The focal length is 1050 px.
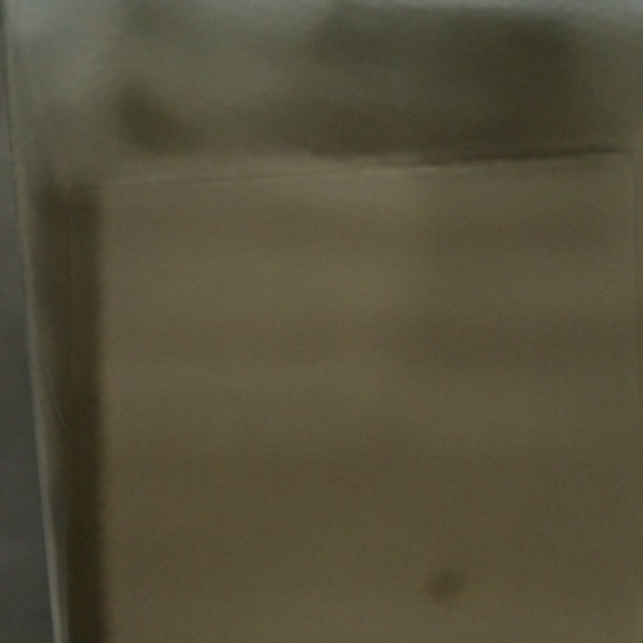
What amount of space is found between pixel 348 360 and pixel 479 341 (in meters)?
0.01

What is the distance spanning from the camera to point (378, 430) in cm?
11.9

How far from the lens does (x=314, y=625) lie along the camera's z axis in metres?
0.12

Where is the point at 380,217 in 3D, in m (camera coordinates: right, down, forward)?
(0.007, -0.012, 0.120)

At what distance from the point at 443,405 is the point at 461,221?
0.068 feet

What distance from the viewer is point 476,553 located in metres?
0.12

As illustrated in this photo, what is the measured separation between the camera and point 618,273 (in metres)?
0.12

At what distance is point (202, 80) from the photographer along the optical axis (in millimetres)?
124

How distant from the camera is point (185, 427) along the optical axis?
11.7 cm

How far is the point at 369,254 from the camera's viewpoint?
0.12m

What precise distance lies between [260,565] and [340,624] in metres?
0.01

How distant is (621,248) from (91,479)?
6.6 centimetres

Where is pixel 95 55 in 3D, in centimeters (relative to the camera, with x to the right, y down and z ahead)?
(-2.6, -3.0, 12.4)

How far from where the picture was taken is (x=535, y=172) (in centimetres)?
12.1

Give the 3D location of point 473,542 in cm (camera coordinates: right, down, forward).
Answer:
(1.7, 2.5, 11.9)

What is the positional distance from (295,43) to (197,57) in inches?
0.45

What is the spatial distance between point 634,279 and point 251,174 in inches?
1.78

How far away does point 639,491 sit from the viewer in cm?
12.1
